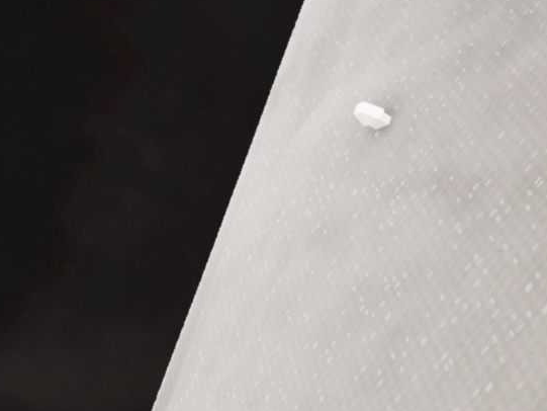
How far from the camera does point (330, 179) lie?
88.3 cm

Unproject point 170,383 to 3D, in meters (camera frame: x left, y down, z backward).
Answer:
(0.093, 0.160, -0.969)

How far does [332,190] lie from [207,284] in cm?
19.1

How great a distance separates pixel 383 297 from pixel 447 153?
0.11 metres

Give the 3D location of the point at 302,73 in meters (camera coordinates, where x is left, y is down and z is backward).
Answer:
(-0.029, -0.128, -1.044)

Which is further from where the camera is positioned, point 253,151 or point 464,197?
point 253,151

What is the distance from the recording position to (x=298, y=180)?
0.94m

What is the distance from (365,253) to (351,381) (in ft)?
0.34

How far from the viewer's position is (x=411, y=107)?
819 millimetres

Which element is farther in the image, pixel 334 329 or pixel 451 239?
pixel 334 329

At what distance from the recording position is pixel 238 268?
3.150ft

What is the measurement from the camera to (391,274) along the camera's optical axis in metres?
0.73

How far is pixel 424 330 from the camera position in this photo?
0.67m

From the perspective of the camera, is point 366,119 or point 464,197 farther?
point 366,119

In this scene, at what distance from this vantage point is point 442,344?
643 mm

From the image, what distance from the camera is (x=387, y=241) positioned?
2.476 ft

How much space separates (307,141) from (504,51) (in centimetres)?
25.9
